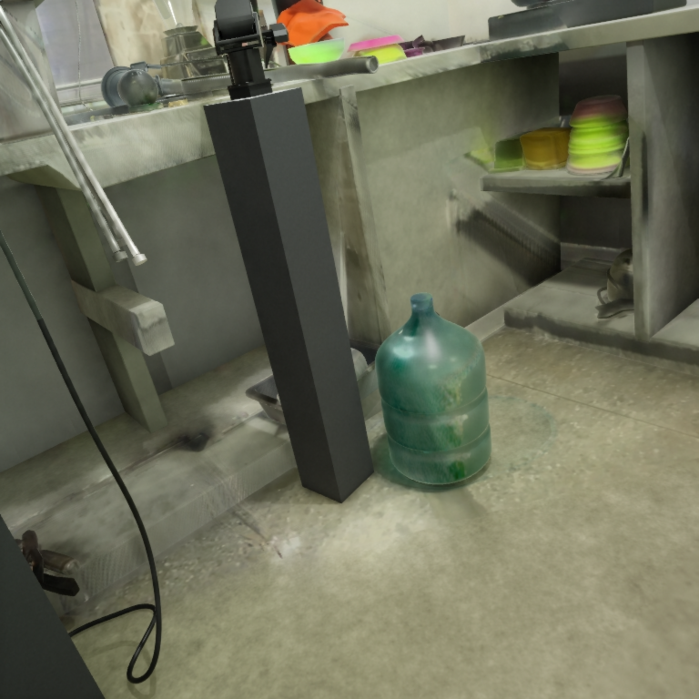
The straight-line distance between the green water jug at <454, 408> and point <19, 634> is 37.1 in.
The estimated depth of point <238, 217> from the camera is 48.7 in.
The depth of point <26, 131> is 42.4 in.
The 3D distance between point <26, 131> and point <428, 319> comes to 35.5 in.
